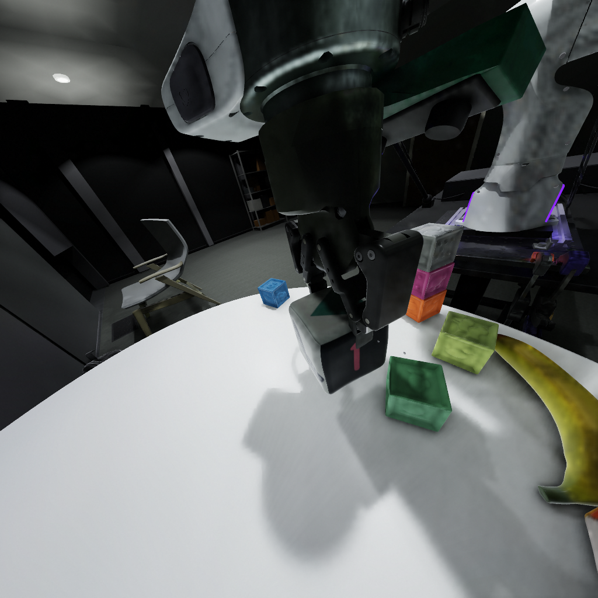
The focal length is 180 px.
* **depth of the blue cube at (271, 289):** 44.4 centimeters
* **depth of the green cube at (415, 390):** 19.4 centimeters
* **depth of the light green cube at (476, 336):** 23.2 centimeters
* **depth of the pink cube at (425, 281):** 28.7 centimeters
